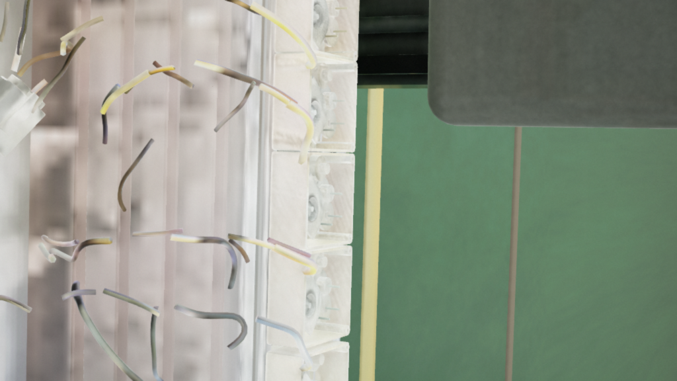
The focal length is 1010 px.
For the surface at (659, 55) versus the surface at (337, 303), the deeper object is the surface at (659, 55).
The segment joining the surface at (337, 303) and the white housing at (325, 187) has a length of 7 cm.
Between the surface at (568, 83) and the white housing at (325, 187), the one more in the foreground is the white housing at (325, 187).
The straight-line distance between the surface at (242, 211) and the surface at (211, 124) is 5 cm.
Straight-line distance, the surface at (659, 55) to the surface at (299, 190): 27 cm.
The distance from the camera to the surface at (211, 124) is 50 cm.
